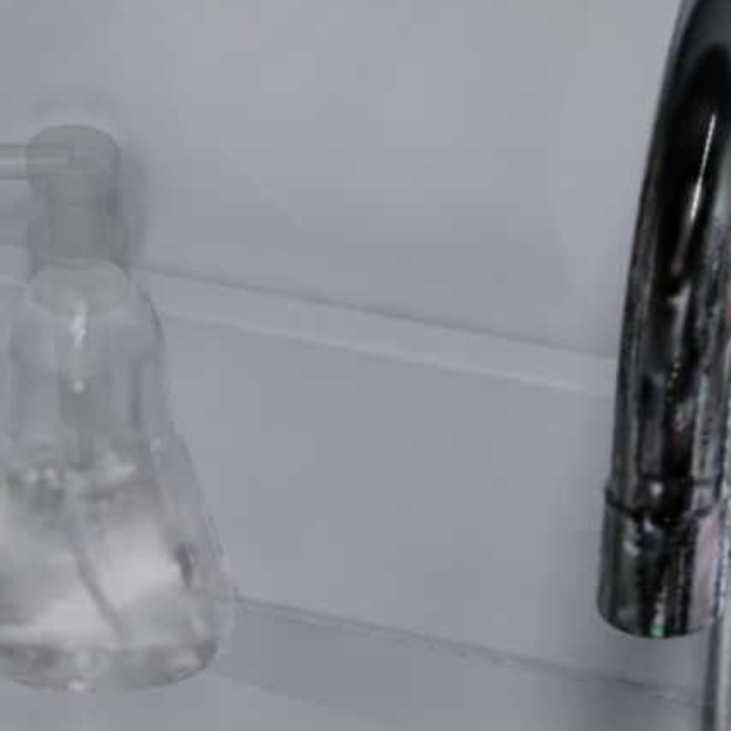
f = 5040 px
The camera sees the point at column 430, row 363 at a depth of 1.53 meters.
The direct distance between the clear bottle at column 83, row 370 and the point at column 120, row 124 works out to 0.08 meters.
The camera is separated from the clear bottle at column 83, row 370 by 1.52 meters.
